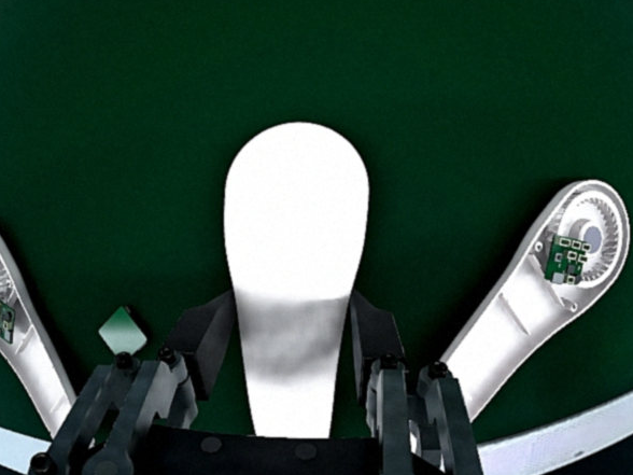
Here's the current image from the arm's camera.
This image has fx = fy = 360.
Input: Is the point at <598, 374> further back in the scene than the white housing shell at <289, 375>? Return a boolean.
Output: true
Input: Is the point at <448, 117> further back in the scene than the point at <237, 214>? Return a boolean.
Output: true
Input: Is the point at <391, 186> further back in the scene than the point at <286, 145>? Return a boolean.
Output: true
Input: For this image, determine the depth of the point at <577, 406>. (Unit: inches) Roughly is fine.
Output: 7in
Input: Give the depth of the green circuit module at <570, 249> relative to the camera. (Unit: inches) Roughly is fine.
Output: 6in
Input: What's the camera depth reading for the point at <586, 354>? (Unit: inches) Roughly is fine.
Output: 7in
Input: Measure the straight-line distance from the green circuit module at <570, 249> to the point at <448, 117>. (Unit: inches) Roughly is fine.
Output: 4in
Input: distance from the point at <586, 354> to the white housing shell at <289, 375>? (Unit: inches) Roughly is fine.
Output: 7in
